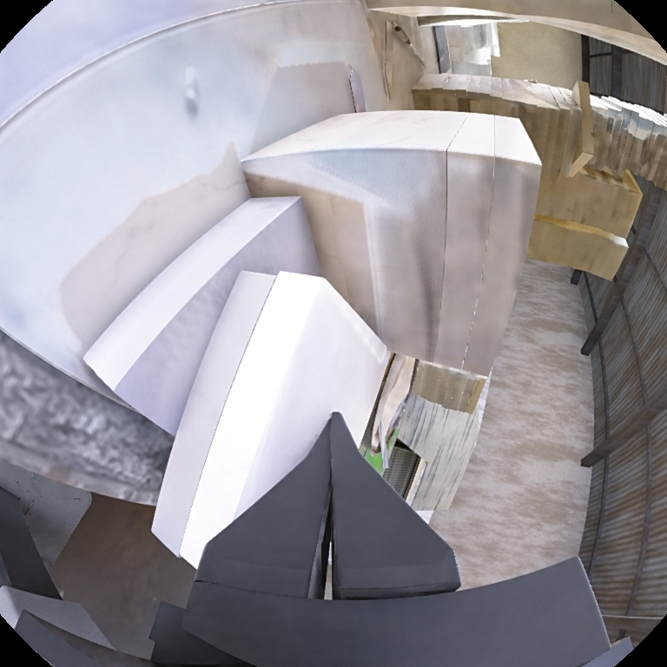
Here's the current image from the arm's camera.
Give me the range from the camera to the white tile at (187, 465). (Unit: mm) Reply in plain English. Estimated at 76mm.
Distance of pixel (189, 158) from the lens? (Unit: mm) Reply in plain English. Somewhere near 88mm.
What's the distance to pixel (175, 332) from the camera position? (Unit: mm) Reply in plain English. I'd estimate 75mm.
